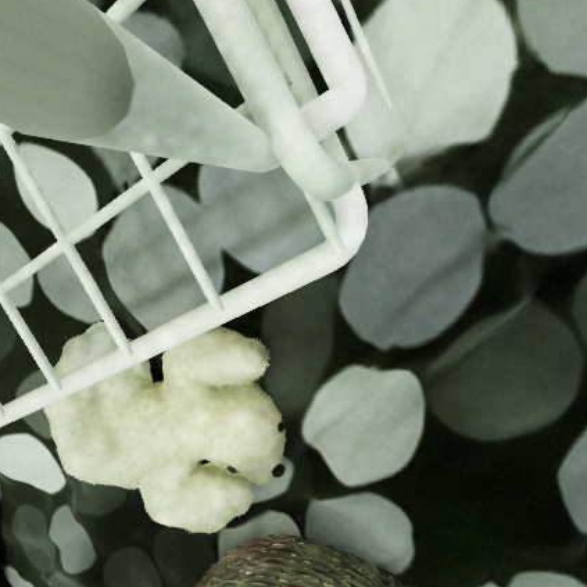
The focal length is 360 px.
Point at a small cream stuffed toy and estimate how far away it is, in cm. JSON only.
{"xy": [218, 415], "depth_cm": 22.0}
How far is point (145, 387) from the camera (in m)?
0.25
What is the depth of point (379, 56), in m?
0.20
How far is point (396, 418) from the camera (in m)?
0.22
